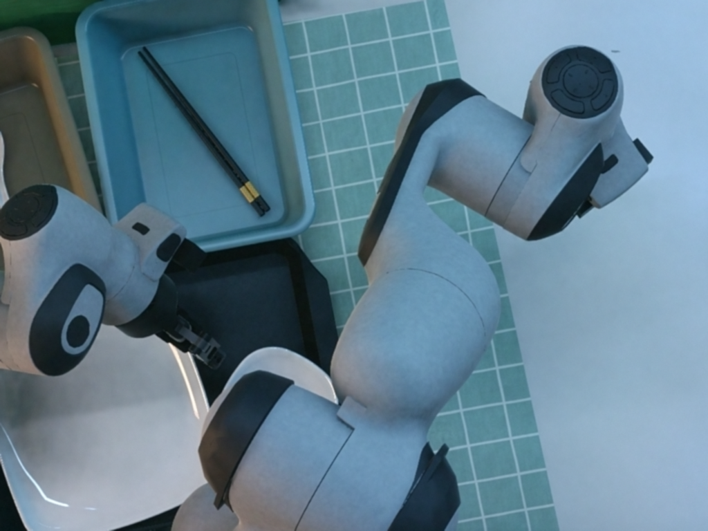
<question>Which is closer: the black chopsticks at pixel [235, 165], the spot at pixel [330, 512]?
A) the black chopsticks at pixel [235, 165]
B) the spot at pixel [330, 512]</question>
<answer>B</answer>
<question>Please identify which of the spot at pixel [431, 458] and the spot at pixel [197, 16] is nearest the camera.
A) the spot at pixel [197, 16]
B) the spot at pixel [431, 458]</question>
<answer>B</answer>
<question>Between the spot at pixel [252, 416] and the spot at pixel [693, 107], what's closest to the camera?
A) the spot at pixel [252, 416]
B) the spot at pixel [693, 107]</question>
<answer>A</answer>
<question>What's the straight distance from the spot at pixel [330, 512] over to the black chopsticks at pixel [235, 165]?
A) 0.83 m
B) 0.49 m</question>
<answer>A</answer>
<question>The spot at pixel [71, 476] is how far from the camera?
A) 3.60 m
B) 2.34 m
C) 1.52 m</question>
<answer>B</answer>
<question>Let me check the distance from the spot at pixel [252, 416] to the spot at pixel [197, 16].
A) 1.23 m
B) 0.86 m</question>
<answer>B</answer>
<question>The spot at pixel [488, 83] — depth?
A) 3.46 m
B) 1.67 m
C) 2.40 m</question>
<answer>C</answer>
